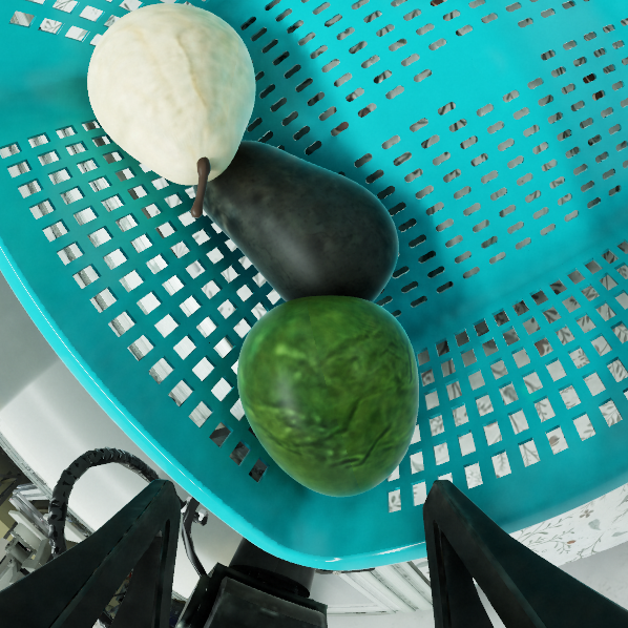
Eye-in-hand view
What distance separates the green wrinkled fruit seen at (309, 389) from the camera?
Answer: ~9.1 cm.
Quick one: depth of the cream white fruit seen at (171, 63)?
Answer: ~8.5 cm.
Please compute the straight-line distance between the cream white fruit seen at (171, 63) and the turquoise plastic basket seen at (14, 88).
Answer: ~7.8 cm.
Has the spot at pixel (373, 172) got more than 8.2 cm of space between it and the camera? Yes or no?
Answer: Yes.
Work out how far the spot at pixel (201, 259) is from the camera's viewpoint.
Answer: ~14.3 cm.
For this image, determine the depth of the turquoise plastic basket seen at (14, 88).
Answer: ~8.6 cm.
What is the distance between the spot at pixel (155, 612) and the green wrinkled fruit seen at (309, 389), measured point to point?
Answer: ~7.7 cm.
